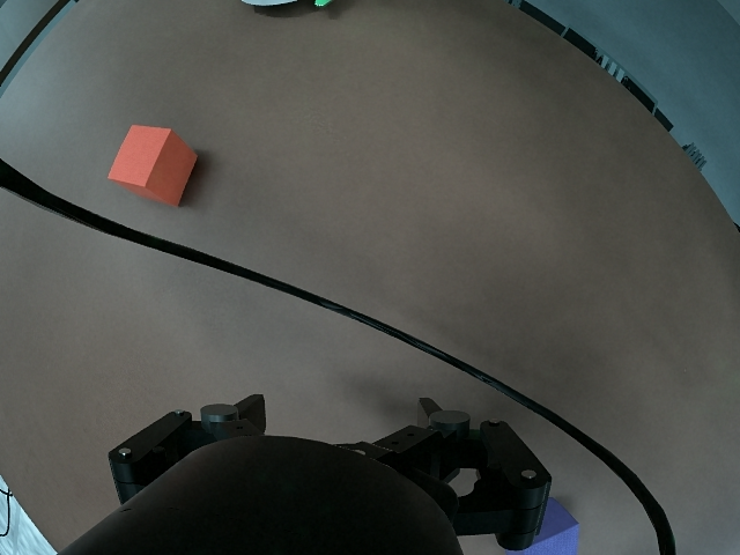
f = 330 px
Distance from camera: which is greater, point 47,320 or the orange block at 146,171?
My answer is point 47,320.
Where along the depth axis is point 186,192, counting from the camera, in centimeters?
30.0 centimeters or so.
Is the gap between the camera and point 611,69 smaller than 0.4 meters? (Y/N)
N.
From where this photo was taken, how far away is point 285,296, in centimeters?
28.7 centimeters from the camera.
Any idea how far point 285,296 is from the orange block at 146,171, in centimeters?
Roughly 17.7 centimeters.
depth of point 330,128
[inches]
Around 12.0 inches.
